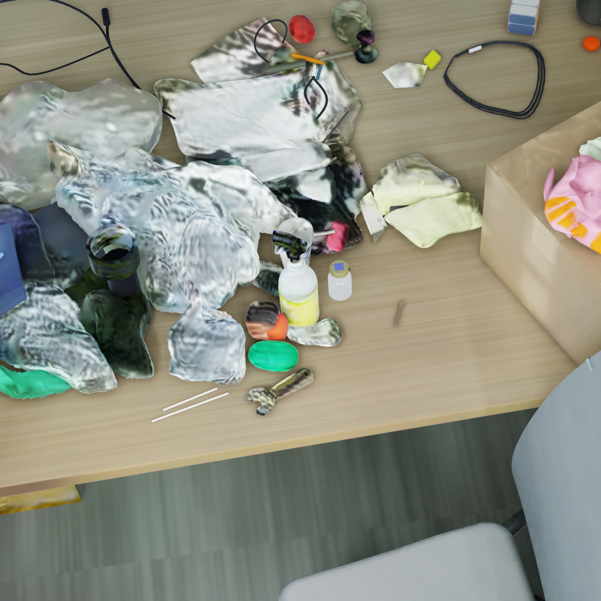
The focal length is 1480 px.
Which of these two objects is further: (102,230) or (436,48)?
(436,48)

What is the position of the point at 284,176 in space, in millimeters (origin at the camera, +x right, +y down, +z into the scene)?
(-30, -234, 2778)

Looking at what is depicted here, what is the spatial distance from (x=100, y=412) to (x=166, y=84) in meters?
0.74

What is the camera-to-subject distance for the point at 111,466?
249.5cm

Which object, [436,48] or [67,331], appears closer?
[67,331]

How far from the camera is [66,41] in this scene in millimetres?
3075

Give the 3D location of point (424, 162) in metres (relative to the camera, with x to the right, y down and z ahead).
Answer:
(0.236, -0.262, 2.805)

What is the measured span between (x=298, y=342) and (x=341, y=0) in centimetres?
86.5

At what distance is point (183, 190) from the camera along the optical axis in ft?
8.93

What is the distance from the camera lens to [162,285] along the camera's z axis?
259.9 centimetres

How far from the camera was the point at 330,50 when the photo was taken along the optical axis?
3023mm

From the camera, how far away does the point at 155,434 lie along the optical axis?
2527mm

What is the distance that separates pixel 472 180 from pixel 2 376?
949mm

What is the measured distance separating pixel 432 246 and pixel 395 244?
6.9cm

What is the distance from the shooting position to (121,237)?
2592 mm

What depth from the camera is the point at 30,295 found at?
2.62 meters

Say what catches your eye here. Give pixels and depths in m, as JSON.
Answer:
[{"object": "pale yellow cloth", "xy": [416, 184], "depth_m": 2.744}, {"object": "black rag", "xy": [109, 315], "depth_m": 2.582}, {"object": "plastic bag", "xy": [77, 355], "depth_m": 2.549}, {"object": "whitish bag", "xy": [256, 197], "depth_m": 2.705}]

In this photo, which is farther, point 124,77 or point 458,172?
point 124,77
